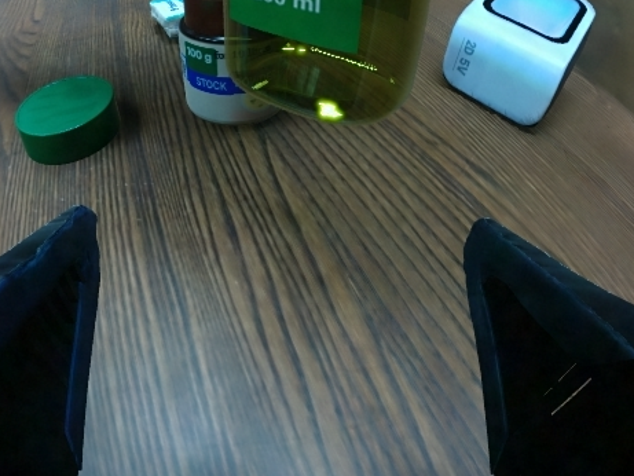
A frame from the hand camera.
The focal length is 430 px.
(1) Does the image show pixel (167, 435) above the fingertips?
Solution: no
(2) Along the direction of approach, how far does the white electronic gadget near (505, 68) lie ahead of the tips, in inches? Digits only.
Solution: 7.5
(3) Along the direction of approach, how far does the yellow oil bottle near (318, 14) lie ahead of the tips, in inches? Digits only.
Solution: 1.2
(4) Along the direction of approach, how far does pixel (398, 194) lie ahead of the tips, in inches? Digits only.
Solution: 4.1
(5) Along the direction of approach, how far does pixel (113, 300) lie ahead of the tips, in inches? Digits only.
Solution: 1.3
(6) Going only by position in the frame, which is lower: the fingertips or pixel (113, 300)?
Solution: pixel (113, 300)
